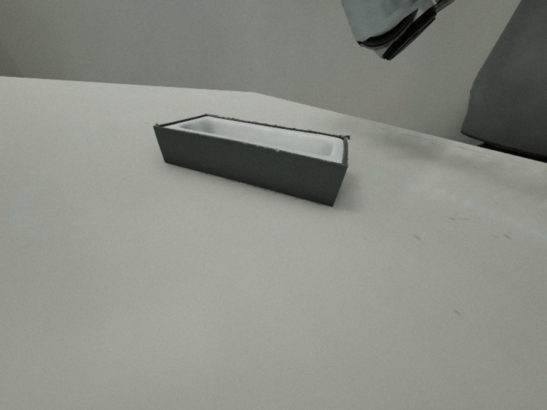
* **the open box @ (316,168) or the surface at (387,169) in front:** The open box @ (316,168)
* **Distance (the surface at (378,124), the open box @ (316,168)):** 0.309 m
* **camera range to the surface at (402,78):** 1.224 m
